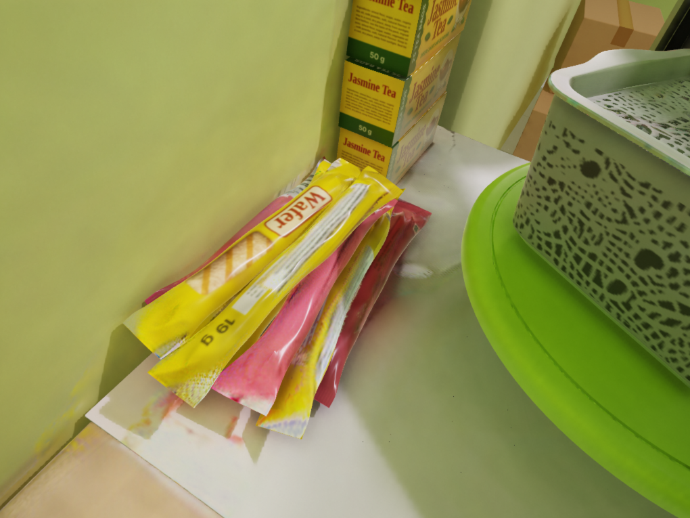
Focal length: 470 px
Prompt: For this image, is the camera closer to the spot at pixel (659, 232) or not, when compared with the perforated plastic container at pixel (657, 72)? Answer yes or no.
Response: yes

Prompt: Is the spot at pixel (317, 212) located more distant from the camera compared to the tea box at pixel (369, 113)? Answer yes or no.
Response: no

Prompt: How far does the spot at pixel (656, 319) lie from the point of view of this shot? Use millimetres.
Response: 249 mm

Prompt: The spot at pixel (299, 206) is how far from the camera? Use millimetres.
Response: 325 mm

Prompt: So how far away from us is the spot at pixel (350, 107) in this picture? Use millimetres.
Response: 397 mm

